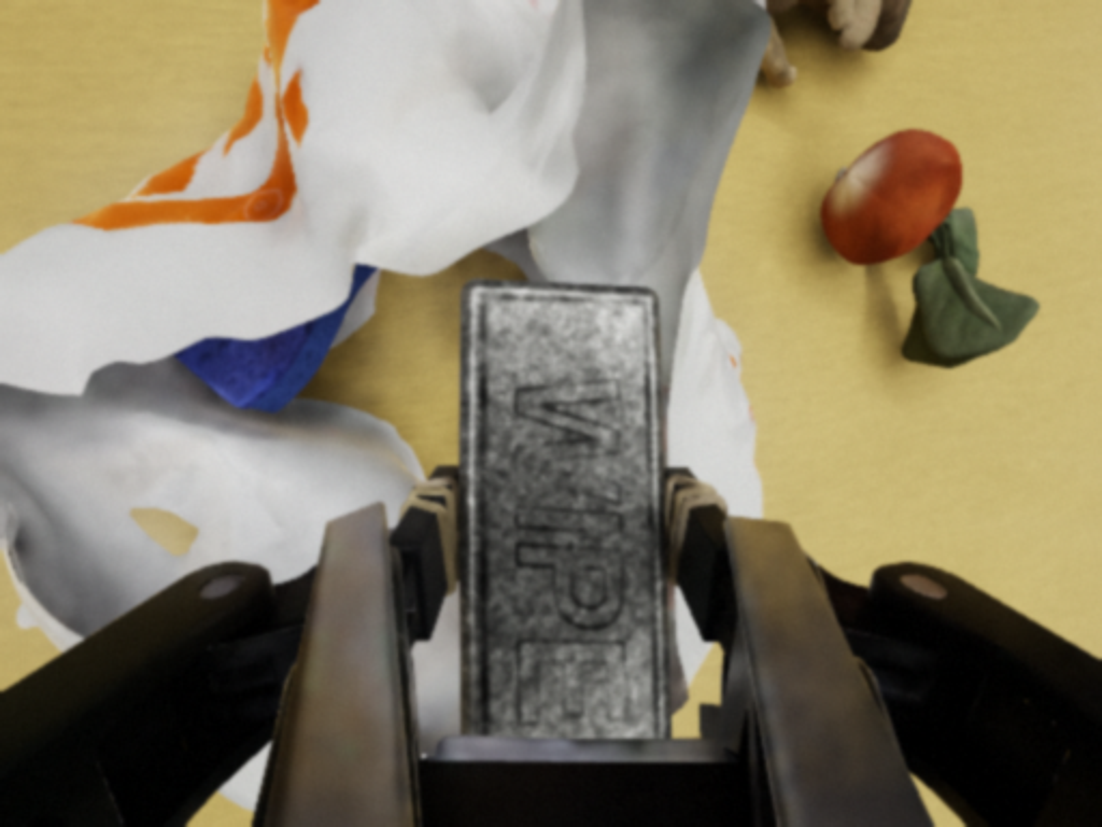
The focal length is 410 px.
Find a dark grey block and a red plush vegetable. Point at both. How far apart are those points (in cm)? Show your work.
Dark grey block: pixel (580, 386), depth ≈ 9.8 cm
Red plush vegetable: pixel (881, 192), depth ≈ 26.6 cm
Gap in the image plane ≈ 24.7 cm
Depth gap = 26.6 - 9.8 = 16.8 cm
Distance = √(gap in the image plane² + depth gap²) = √(24.7² + 16.8²) = 29.9 cm
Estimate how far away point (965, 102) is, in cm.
36.6
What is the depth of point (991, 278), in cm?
37.5
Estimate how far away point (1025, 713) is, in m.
0.053
